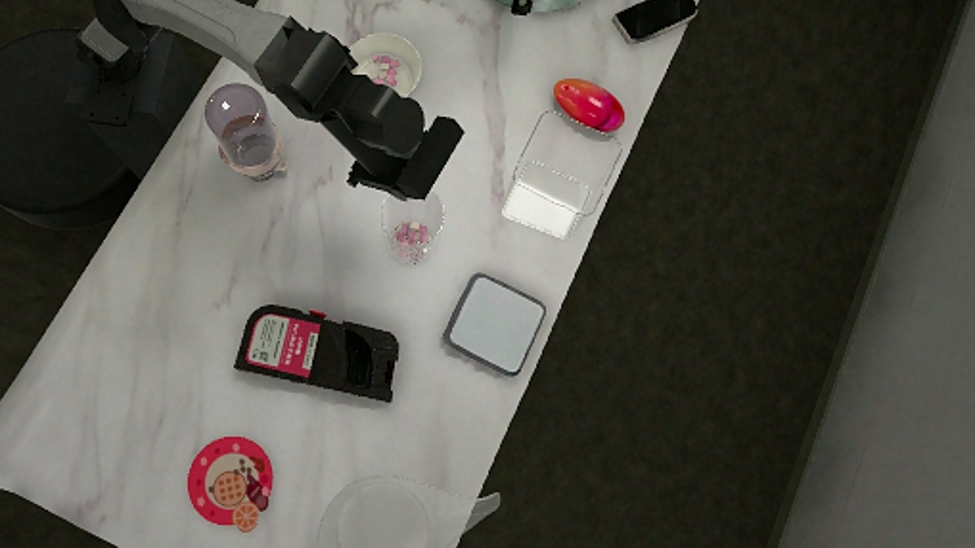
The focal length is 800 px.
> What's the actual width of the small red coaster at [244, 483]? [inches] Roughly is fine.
5
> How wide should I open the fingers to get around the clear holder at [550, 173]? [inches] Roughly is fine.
5
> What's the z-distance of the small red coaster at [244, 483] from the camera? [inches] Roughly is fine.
43
